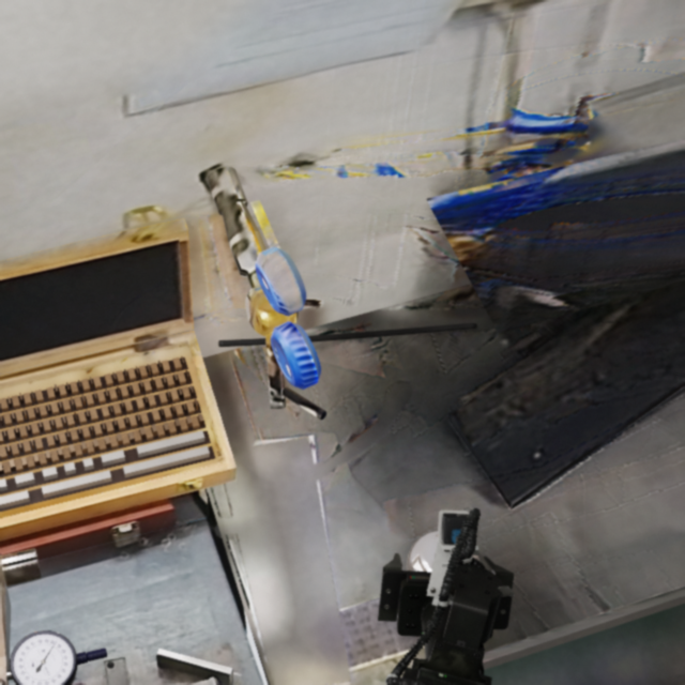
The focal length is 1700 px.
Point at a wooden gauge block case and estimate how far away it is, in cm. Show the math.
Pixel: (135, 445)
Edge pixels: (65, 244), (119, 510)
Size in pixels = √((119 - 65)² + (510 - 244)²) = 271 px
Physical size ≈ 29.7 cm
Depth = focal length × physical size / size in pixels = 1700 × 29.7 / 271 = 186.3 cm
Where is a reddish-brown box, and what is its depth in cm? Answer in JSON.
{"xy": [168, 514], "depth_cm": 188.4}
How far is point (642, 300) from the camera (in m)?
2.141
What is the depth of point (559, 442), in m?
2.029
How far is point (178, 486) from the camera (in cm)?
185.8
